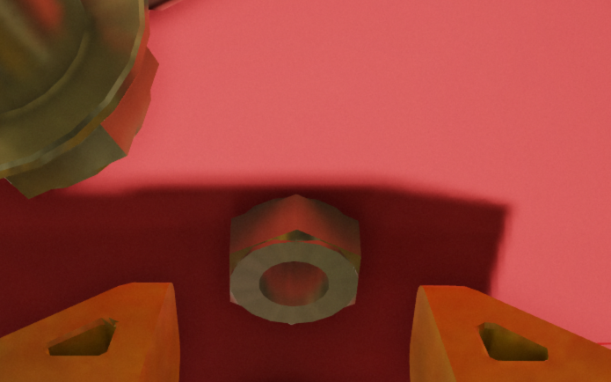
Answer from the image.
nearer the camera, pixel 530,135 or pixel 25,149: pixel 25,149
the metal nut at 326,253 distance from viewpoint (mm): 102
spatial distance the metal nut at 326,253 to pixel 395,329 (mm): 24
